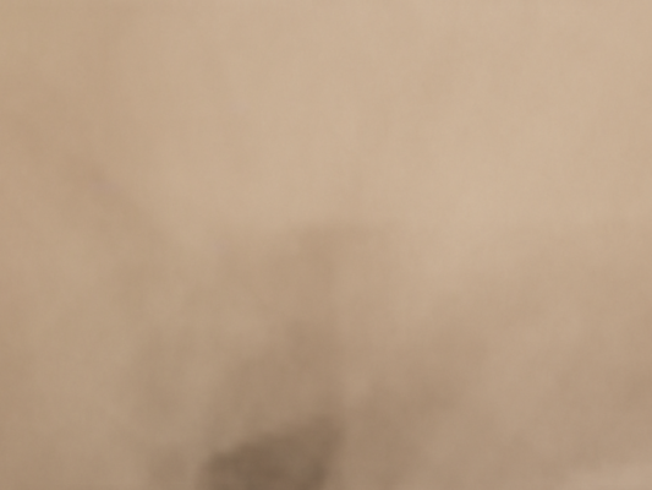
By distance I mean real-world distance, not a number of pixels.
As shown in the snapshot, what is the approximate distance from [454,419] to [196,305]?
6.8cm

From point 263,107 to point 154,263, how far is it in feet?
0.148

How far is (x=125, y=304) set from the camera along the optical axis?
156mm

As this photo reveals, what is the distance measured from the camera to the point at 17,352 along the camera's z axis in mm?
156

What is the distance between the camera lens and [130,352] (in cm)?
15.7

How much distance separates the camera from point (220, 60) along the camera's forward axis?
154mm

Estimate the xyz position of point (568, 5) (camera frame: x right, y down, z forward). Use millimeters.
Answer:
(57, -56, 156)

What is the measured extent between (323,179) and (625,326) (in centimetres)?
8.1

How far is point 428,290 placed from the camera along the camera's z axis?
15.9 cm

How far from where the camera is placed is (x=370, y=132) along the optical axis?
0.156 metres

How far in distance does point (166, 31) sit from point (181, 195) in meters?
0.038

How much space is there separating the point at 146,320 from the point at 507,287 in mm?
87

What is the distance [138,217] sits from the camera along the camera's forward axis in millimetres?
155

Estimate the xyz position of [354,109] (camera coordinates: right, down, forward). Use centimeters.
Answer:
(0.7, -3.2, 15.5)

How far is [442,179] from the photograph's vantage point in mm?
157

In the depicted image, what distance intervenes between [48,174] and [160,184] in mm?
27

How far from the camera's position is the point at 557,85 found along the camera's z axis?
15.7 cm

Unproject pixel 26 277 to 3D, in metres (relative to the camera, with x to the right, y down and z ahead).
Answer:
(-0.071, 0.008, 0.155)
